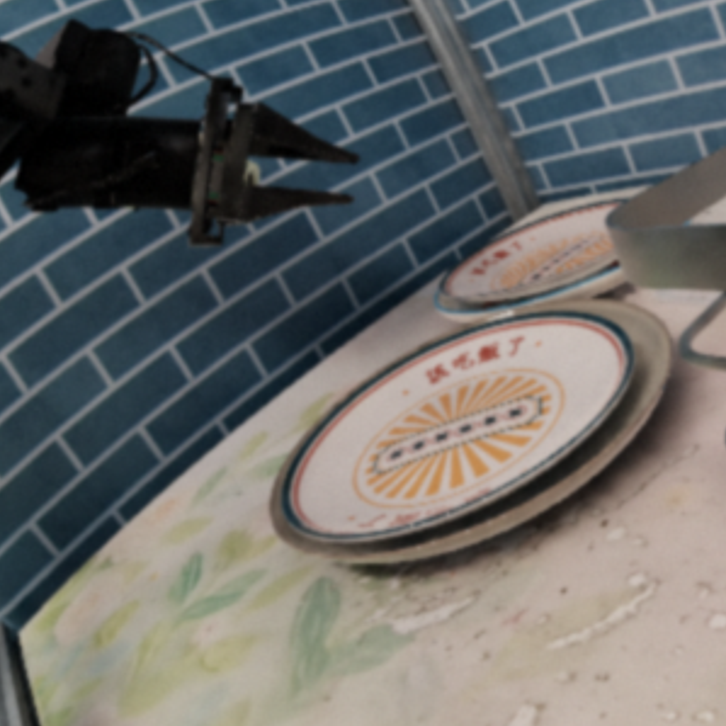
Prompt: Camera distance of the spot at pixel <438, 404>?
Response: It's 347 millimeters away.

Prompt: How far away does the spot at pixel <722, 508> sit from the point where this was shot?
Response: About 191 millimeters from the camera.

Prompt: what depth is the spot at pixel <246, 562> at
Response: 330 millimeters from the camera.

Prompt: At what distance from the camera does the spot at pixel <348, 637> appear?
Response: It's roughly 233 millimeters from the lens.

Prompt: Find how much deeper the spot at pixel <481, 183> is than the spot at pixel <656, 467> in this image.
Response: 556 millimeters farther.

